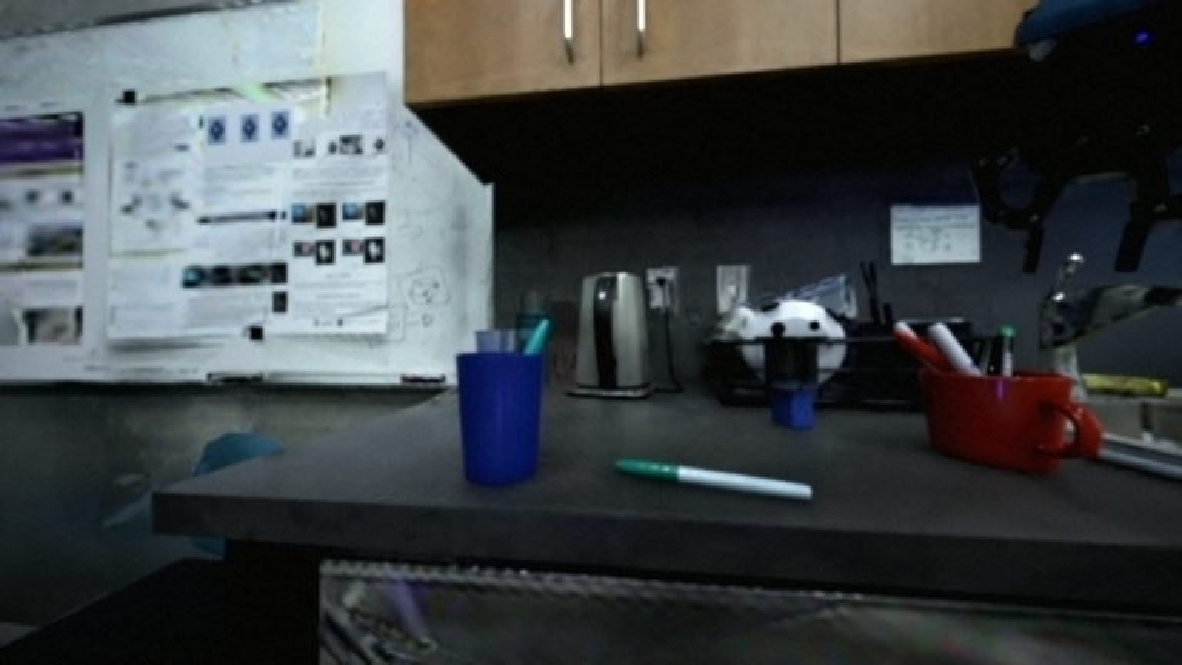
What's the minimum gripper opening that fits around the silver electric kettle located at (x=622, y=336)? Answer: approximately 5.2 inches
What's the minimum gripper opening that fits around the blue cup located at (x=513, y=391)? Answer: approximately 2.5 inches
Find which of the white marker located at (x=967, y=364) and the yellow sponge lies farther from the camera. Answer: the yellow sponge
Actual length of the blue cup located at (x=513, y=391), please. Answer: approximately 4.8 inches
Please identify which of the dark cylindrical container located at (x=791, y=373) and the red cup located at (x=1013, y=431) is nearest the camera. Answer: the red cup
Compare the depth of the blue cup located at (x=513, y=391) and the silver electric kettle located at (x=622, y=336). Which is farther? Answer: the silver electric kettle
